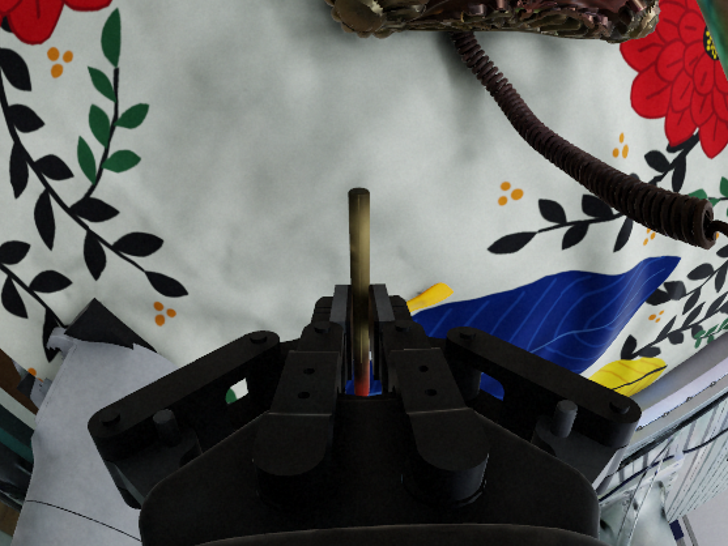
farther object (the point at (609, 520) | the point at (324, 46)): The point at (609, 520)
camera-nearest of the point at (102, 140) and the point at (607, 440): The point at (607, 440)
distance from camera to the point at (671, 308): 33.3 centimetres
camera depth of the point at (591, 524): 4.8 centimetres
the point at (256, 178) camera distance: 23.7 centimetres
